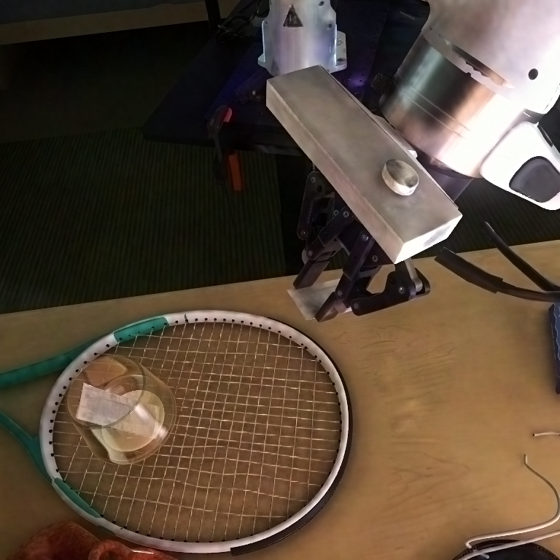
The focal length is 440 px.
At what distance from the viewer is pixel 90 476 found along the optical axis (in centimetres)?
47.9

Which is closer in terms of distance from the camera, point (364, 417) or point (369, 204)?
point (369, 204)

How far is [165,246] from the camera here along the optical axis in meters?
1.75

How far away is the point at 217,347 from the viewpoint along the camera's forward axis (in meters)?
0.55

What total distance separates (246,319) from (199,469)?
0.19 metres

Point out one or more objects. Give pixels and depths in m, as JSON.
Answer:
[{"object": "white cable", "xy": [490, 549], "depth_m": 0.375}, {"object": "tennis racket", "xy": [44, 445], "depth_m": 0.477}, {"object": "glass", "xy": [141, 384], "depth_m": 0.501}]

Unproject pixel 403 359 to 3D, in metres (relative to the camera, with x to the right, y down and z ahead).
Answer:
(0.152, 0.098, 0.540)

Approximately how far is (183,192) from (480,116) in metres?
1.83

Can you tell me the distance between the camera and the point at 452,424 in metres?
0.49

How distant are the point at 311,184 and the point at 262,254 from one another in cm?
133.1

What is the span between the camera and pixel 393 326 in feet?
1.87

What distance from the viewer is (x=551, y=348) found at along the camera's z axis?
21.08 inches

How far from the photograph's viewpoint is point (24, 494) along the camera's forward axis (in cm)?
47.2

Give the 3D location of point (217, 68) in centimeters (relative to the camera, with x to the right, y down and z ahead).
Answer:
(-14.9, -50.7, 104.9)

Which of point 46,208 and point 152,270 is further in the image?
point 46,208

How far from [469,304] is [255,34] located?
892 mm

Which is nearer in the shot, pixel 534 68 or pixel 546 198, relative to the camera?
pixel 534 68

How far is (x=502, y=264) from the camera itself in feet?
2.04
